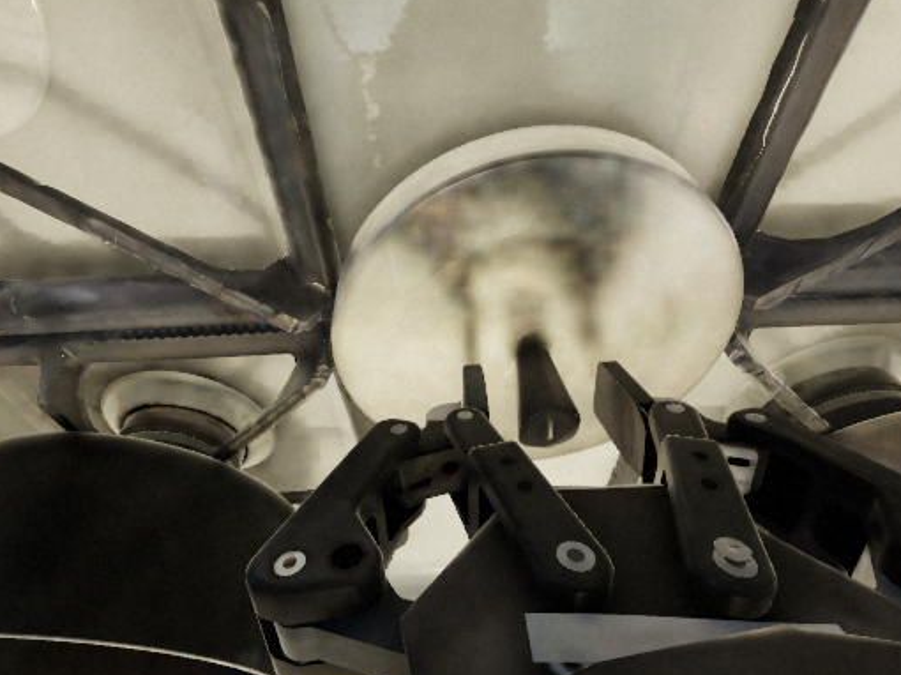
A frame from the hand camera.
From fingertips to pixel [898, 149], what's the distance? Roughly 17.3 cm
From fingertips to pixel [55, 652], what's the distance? Roughly 32.4 cm
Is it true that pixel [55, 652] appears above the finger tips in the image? No
